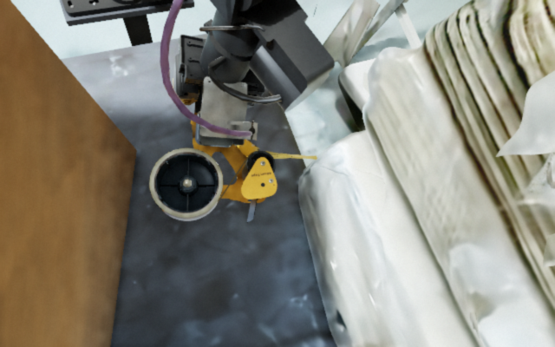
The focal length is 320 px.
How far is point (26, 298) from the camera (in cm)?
18.1
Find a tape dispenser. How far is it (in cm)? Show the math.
Pixel: (192, 193)
Edge pixels: (155, 183), (217, 183)
Size in the image = 217 - 155 = 62 px
True size ≈ 7.6 cm
Depth = focal length × true size / size in the image = 320 × 7.6 / 62 = 39.2 cm
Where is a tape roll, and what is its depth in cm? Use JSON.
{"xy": [218, 198], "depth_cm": 39.1}
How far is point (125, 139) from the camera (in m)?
0.432
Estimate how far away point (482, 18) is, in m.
0.295
